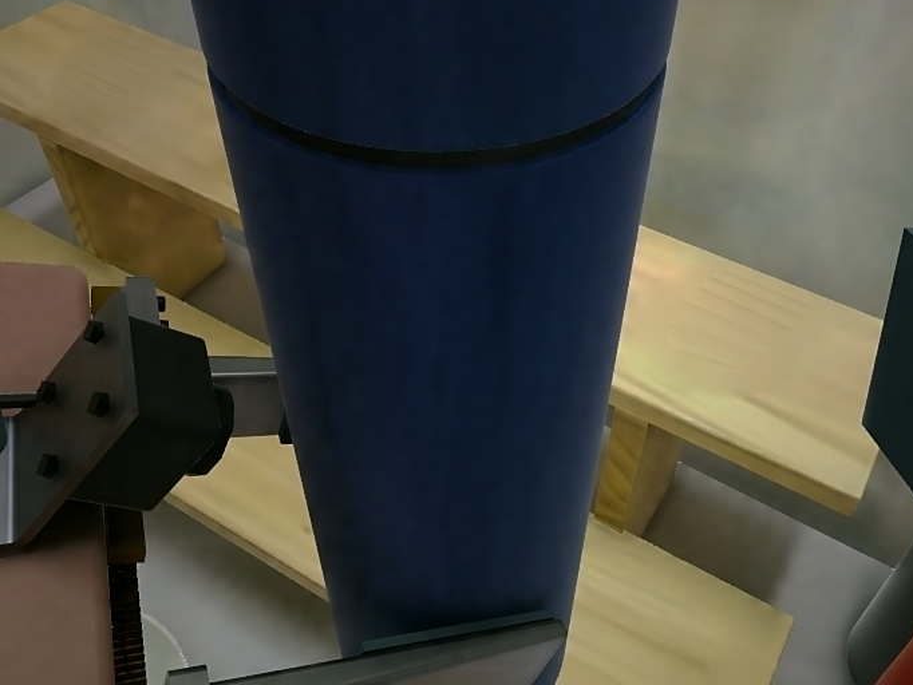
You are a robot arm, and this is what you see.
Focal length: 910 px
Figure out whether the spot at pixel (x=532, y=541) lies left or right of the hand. Hmm, right.
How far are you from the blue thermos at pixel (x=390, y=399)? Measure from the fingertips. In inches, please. Estimated at 2.3 in.
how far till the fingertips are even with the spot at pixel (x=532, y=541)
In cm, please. It's 6.4 cm.
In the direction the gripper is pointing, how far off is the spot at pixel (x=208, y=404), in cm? Something like 6.1 cm.
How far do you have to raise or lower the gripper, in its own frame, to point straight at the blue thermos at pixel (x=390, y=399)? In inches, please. It's 1.4 in down.
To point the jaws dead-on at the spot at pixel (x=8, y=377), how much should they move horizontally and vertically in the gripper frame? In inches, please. Move 3.4 in left and 2.0 in down.
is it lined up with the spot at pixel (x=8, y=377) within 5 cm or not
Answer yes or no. No.
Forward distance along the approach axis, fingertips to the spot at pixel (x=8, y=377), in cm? 8.6 cm along the approach axis.
